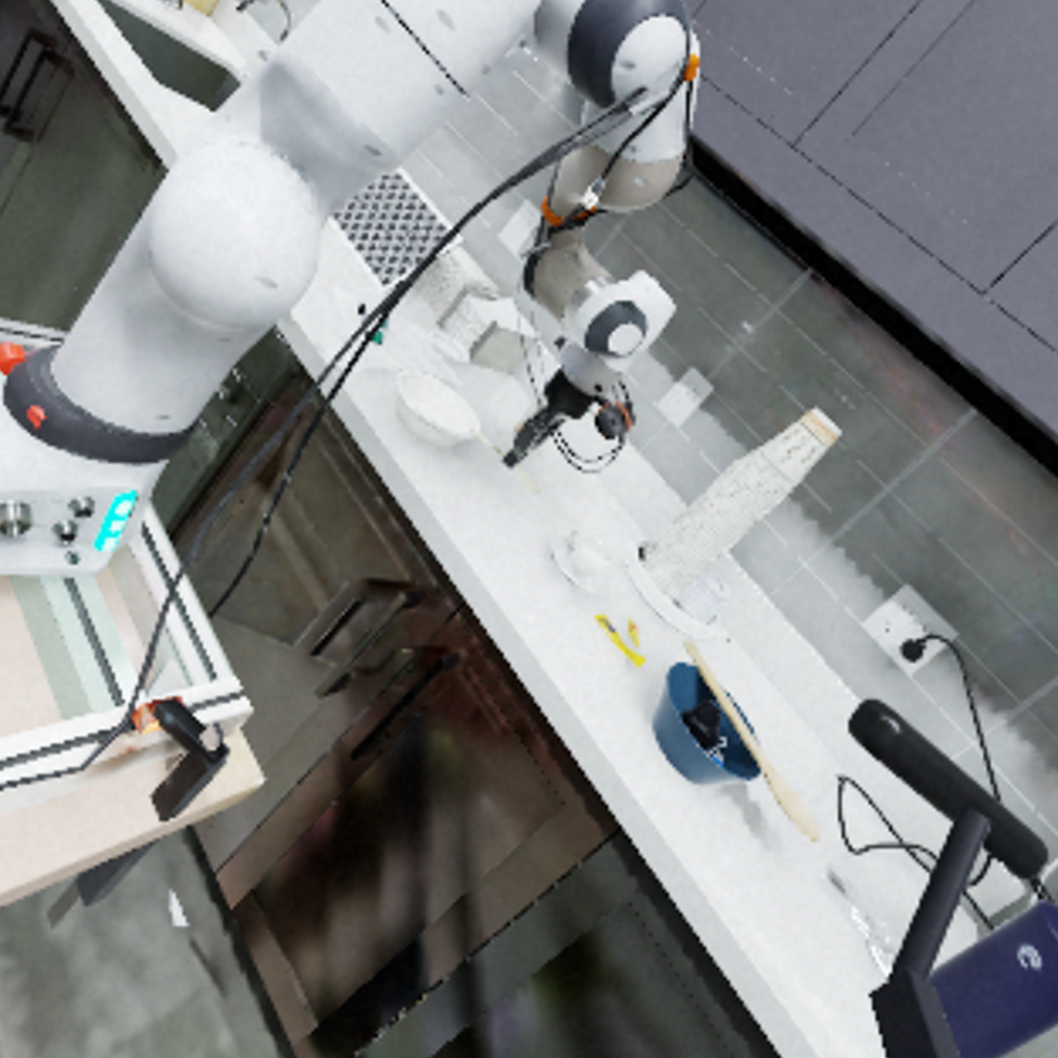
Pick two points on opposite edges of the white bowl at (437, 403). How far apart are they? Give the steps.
Actual span ≈ 13.8 cm
Opposite edges: (395, 375), (459, 439)
Apparent span = √((459 - 395)² + (439 - 375)²) = 91 px
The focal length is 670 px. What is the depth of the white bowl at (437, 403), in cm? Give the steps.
Depth = focal length · actual span / apparent span = 670 · 13.8 / 91 = 101.6 cm
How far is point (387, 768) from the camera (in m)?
0.960
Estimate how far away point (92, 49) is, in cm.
136.7
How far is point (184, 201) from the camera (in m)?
0.426
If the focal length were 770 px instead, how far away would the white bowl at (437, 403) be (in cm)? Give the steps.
Depth = focal length · actual span / apparent span = 770 · 13.8 / 91 = 116.8 cm
